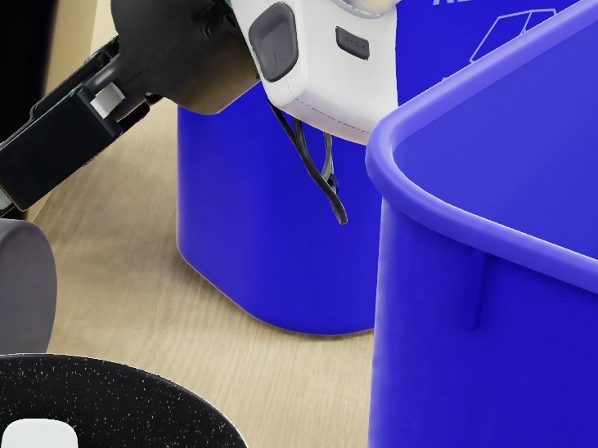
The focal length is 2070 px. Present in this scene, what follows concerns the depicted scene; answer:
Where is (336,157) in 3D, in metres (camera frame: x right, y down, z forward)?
(0.019, -0.034, 1.072)

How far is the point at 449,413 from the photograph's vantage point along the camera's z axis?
2.000ft

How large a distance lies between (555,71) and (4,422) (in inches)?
12.99

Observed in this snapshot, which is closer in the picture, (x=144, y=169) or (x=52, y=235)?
(x=52, y=235)

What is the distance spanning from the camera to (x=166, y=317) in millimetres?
1134

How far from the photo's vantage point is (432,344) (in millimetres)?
604

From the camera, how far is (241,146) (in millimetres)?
1106

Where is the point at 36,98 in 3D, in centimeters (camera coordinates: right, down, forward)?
(-14.6, -7.0, 114.9)

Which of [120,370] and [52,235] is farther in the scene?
[52,235]

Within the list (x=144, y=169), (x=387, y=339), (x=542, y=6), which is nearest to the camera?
(x=387, y=339)

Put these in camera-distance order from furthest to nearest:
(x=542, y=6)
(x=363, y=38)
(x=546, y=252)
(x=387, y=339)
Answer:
1. (x=542, y=6)
2. (x=363, y=38)
3. (x=387, y=339)
4. (x=546, y=252)

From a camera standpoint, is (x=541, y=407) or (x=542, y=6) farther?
(x=542, y=6)

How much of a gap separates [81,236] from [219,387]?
0.176m

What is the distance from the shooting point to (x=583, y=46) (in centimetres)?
74.8

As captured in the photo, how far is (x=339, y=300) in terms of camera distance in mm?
1120

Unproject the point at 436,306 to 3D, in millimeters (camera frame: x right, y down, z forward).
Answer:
(39, 24, 598)

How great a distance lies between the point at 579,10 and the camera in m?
0.740

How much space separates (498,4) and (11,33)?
26.2 cm

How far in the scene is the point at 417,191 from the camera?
58.6cm

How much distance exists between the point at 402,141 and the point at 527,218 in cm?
12.6

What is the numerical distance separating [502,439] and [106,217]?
0.658 metres

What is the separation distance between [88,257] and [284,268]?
0.439ft

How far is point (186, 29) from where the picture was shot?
2.877 feet
